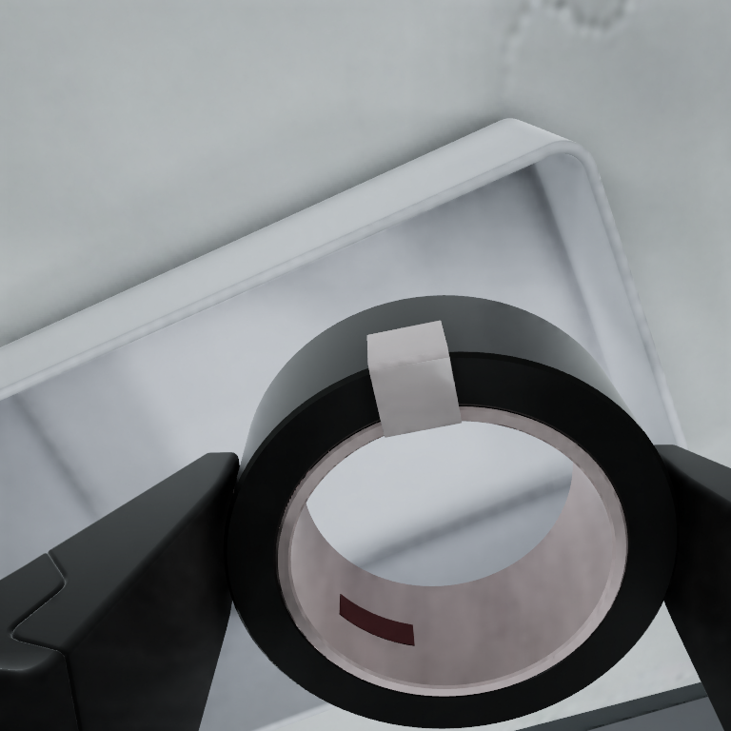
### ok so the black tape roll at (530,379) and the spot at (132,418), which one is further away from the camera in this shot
The spot at (132,418)

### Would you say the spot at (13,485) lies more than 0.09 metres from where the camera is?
Yep

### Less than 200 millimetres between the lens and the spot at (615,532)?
Yep

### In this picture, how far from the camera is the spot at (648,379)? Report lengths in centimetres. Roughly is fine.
18 centimetres

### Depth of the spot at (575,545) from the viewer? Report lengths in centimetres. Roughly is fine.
11 centimetres

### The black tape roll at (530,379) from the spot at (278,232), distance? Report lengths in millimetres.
114 millimetres

